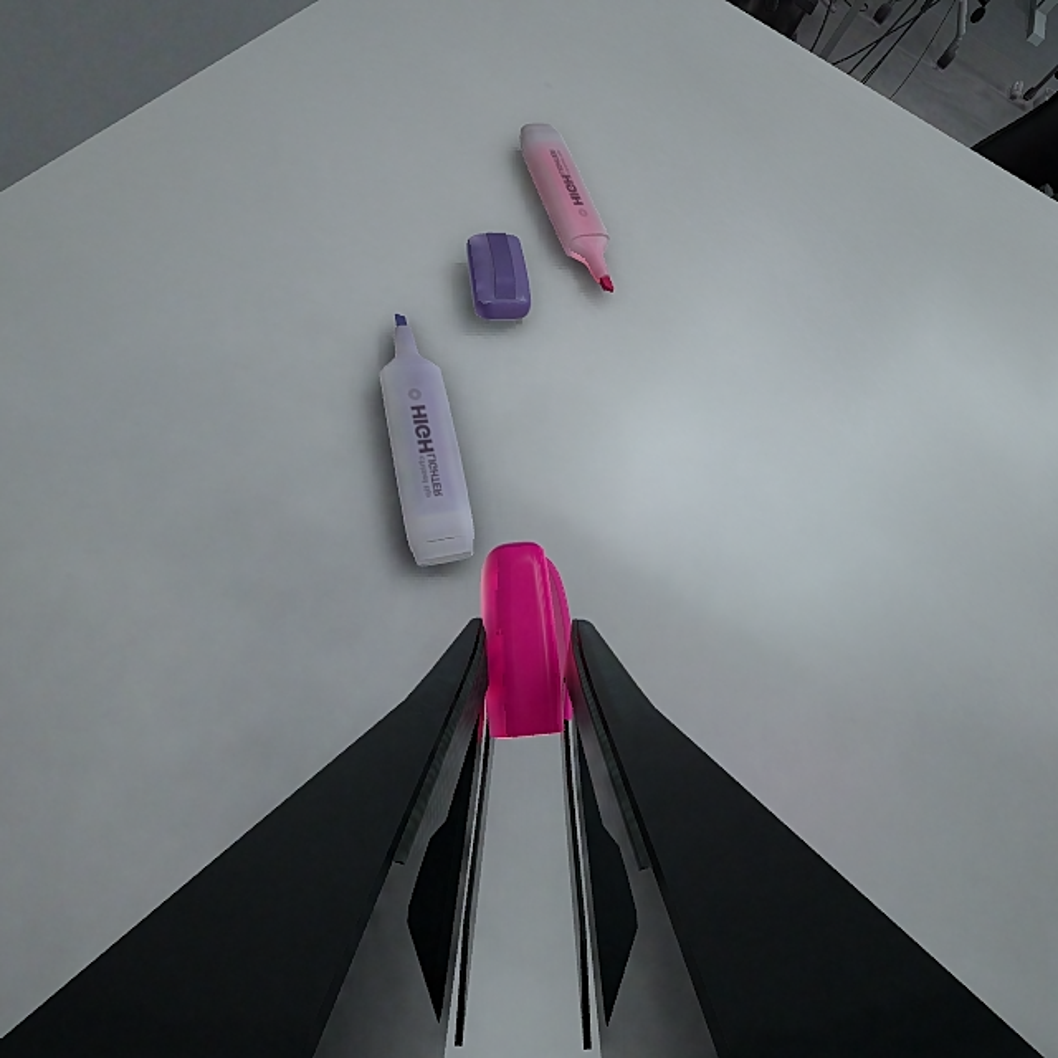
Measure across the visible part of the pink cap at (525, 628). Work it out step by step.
Physical span ≈ 3.6 cm
Edges: (522, 542), (530, 736)
Span in pixels = √((530 - 522)² + (736 - 542)²) = 194 px
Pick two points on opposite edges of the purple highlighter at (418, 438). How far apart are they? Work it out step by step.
Physical span ≈ 2.4 cm
Edges: (390, 444), (454, 432)
Span in pixels = √((454 - 390)² + (444 - 432)²) = 65 px
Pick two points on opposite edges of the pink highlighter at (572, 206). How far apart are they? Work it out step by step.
Physical span ≈ 2.4 cm
Edges: (549, 217), (591, 198)
Span in pixels = √((591 - 549)² + (217 - 198)²) = 46 px
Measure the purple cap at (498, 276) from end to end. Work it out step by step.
Physical span ≈ 3.9 cm
Edges: (492, 233), (505, 320)
Span in pixels = √((505 - 492)² + (320 - 233)²) = 88 px
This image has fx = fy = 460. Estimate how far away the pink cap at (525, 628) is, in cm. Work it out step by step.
Distance from the camera = focal length × physical span / span in pixels = 460 × 3.6 / 194 = 8.5 cm
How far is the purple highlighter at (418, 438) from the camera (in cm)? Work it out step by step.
Distance from the camera = focal length × physical span / span in pixels = 460 × 2.4 / 65 = 17.0 cm
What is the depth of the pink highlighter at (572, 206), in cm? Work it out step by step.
Distance from the camera = focal length × physical span / span in pixels = 460 × 2.4 / 46 = 24.0 cm
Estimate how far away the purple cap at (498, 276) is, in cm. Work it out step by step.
Distance from the camera = focal length × physical span / span in pixels = 460 × 3.9 / 88 = 20.4 cm
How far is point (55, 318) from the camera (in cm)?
17.1
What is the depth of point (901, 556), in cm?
21.9
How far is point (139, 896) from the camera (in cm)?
12.6
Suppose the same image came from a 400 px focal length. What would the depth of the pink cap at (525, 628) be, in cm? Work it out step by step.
Distance from the camera = focal length × physical span / span in pixels = 400 × 3.6 / 194 = 7.4 cm
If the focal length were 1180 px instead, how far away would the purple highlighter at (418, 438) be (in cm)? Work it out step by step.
Distance from the camera = focal length × physical span / span in pixels = 1180 × 2.4 / 65 = 43.6 cm
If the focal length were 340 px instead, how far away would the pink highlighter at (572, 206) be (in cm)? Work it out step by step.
Distance from the camera = focal length × physical span / span in pixels = 340 × 2.4 / 46 = 17.7 cm
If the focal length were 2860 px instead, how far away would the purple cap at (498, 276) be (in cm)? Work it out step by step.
Distance from the camera = focal length × physical span / span in pixels = 2860 × 3.9 / 88 = 126.8 cm
